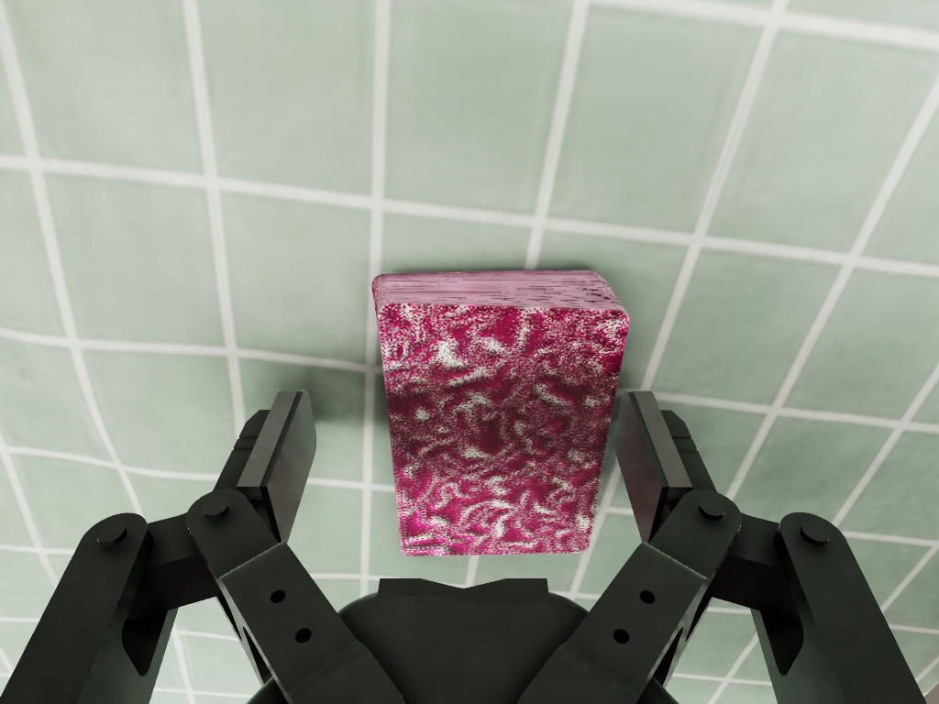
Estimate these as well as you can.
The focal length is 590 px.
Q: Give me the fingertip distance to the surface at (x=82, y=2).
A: 4.9 inches.
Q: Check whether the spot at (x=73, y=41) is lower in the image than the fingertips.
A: No.
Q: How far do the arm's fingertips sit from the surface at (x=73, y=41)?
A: 4.8 inches.
